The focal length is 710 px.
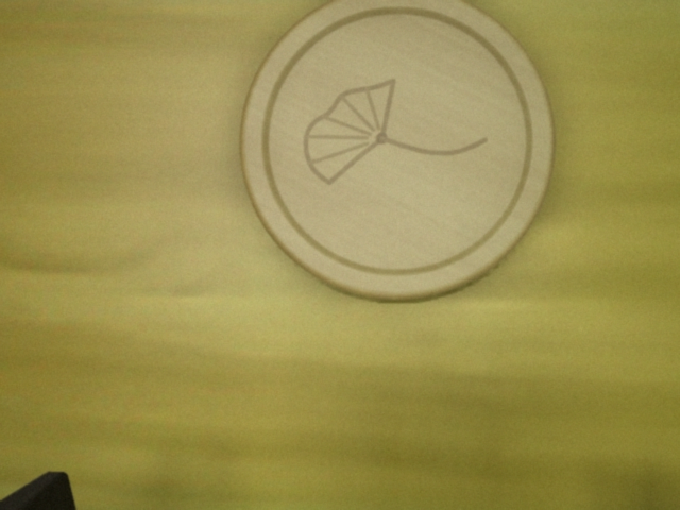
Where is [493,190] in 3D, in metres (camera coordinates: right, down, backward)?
(0.037, -0.016, -0.172)

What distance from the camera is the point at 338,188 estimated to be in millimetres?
174

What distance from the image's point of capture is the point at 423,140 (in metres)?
0.173

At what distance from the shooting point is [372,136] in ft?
0.571

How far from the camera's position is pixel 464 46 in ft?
0.570

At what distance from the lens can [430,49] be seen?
17.4 centimetres

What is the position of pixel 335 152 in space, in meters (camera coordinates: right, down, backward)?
(-0.001, -0.025, -0.174)

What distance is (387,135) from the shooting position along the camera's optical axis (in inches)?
6.84

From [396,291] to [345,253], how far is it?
1.5 centimetres

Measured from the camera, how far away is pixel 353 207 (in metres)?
0.174

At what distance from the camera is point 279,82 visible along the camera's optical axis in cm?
17.5

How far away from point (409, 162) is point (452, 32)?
3.3cm

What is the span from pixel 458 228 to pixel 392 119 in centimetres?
3.1

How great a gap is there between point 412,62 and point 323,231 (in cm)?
4.7

